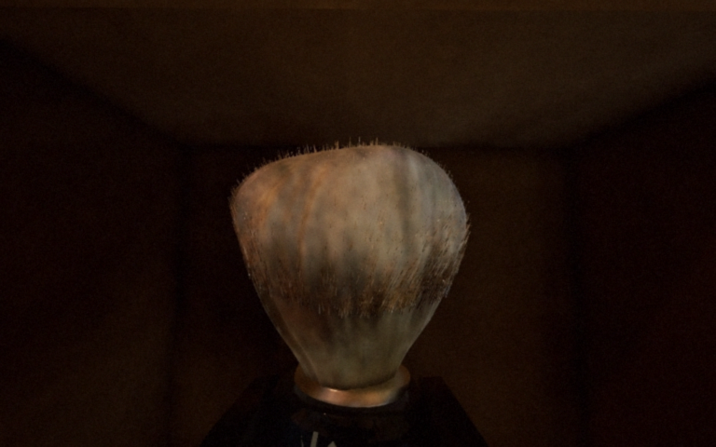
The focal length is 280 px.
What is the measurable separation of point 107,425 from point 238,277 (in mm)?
54

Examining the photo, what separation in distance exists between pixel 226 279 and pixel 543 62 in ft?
0.400

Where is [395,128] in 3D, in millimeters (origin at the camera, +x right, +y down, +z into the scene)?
(13, -33, 100)

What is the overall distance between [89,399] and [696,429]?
16.0 cm

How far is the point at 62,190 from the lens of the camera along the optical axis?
7.0 cm

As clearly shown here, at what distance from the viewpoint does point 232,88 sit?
75 mm

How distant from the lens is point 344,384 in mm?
60

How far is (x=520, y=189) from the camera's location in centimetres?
11.6

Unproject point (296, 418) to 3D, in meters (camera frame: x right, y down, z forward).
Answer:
(-0.013, 0.041, 0.060)

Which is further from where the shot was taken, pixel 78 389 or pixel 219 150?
pixel 219 150

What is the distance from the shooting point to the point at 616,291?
95mm

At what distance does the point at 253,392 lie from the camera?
0.070m

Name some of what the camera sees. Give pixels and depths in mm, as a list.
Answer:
- black handled shaving brush (344, 304): 49 mm

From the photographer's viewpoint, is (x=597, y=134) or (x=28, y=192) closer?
(x=28, y=192)

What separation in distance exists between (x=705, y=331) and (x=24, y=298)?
160 millimetres

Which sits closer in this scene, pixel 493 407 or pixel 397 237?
pixel 397 237

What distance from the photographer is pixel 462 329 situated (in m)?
0.112

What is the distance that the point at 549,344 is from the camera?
0.111 m
